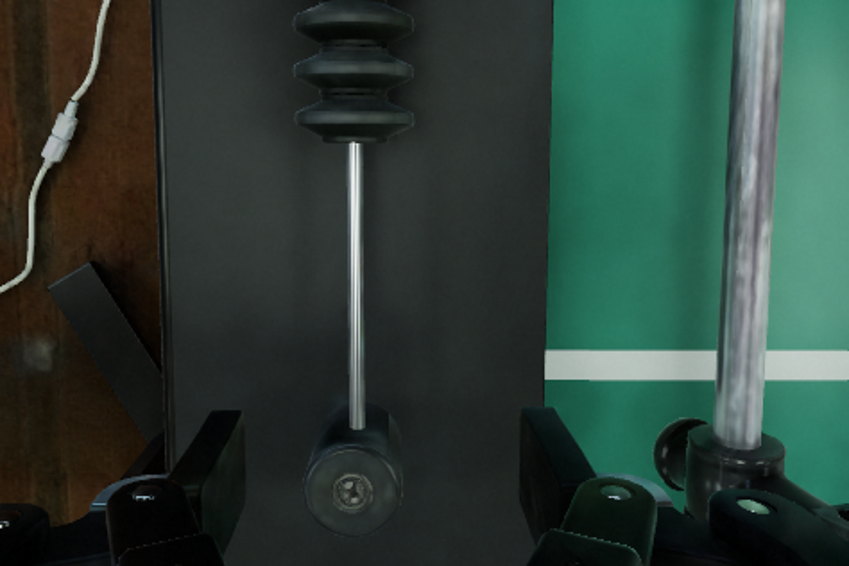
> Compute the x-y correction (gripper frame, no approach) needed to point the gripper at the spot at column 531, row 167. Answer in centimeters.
The in-plane displacement from the gripper axis to the spot at column 531, row 167 amounts to 4.3 cm right and 6.0 cm up.
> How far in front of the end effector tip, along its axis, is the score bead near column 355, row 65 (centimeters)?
Roughly 2.3 cm.
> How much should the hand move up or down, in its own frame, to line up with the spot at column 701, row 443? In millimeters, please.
The TCP, moving up or down in the gripper's own frame to center on the spot at column 701, row 443, needs to go 40 mm down.
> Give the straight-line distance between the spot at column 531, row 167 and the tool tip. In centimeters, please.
approx 9.4 cm
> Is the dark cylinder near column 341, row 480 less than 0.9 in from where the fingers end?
no
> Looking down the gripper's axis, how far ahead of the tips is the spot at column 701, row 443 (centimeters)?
9.6 cm forward.
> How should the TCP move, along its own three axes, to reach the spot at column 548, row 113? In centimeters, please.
The fingertips will meet the spot at column 548, row 113 after a gripper-frame move of 4.8 cm right, 7.6 cm up and 5.8 cm forward.
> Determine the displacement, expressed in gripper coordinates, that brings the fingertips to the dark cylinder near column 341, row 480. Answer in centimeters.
Move the gripper 1.1 cm left, 2.0 cm down and 2.5 cm forward.
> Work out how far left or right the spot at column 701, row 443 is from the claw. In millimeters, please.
Roughly 113 mm right.
